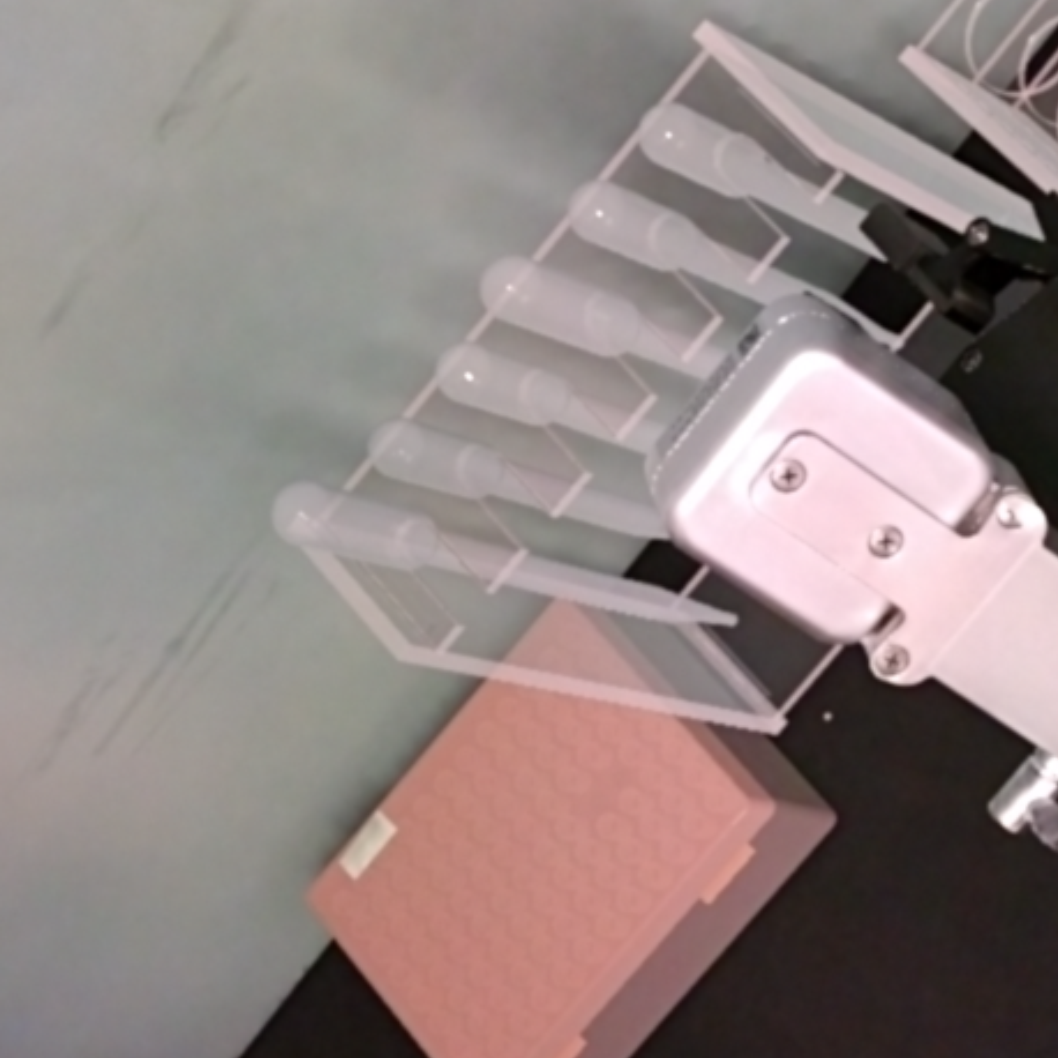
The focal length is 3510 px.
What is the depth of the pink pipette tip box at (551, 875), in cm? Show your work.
Actual span: about 11.6 cm
Endpoints: (411, 1034), (690, 718)
Apparent span = sqrt((690 - 411)^2 + (1034 - 718)^2) = 422 px
Distance from the camera = focal length * actual span / apparent span = 3510 * 11.6 / 422 = 96.5 cm
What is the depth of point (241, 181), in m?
0.76
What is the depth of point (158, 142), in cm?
73.0
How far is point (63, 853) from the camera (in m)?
0.89
